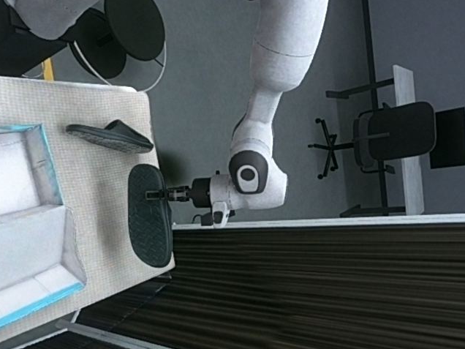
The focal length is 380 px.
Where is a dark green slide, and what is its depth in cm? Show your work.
Location: (153, 235)
Endpoints: (150, 164), (150, 266)
Apparent span = 266 - 164 = 102 px
True span: about 26.5 cm
Depth = focal length * true span / apparent span = 380 * 26.5 / 102 = 98.7 cm
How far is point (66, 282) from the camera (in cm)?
95.1
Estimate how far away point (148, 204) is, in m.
0.974
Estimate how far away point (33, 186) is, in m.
0.954
